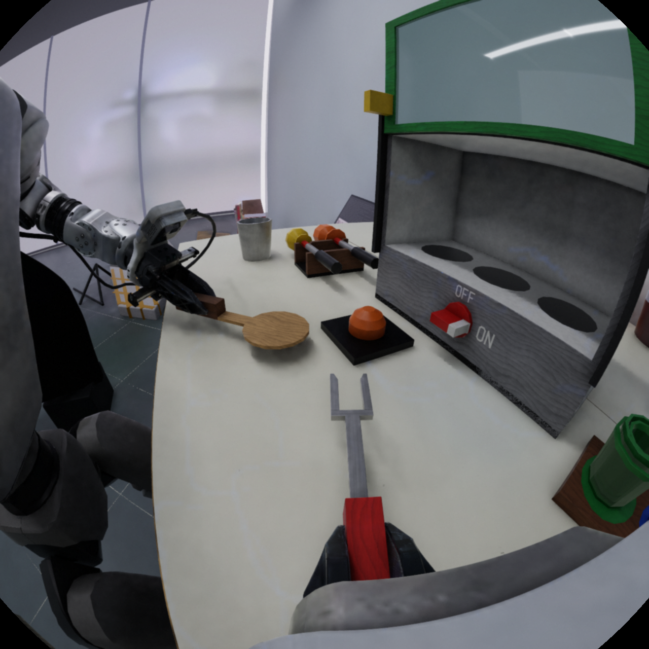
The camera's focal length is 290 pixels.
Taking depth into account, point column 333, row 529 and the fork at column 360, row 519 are 6 centimeters apart.
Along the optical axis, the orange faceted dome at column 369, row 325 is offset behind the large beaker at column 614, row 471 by 19 centimeters.
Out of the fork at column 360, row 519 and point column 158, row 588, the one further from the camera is point column 158, row 588.
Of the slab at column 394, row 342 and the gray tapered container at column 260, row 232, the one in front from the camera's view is the slab.
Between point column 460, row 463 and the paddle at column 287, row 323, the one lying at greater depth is the paddle at column 287, row 323.
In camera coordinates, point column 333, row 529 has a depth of 14 centimeters.
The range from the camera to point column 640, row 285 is 10 centimeters.
